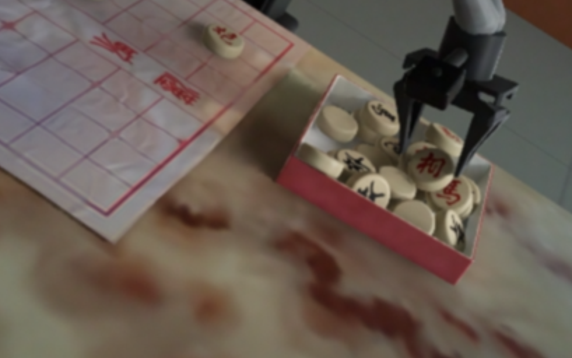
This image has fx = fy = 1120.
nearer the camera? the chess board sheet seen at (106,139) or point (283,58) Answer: The chess board sheet seen at (106,139)
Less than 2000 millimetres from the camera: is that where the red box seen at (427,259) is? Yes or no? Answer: Yes
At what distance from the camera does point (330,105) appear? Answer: 1194 millimetres
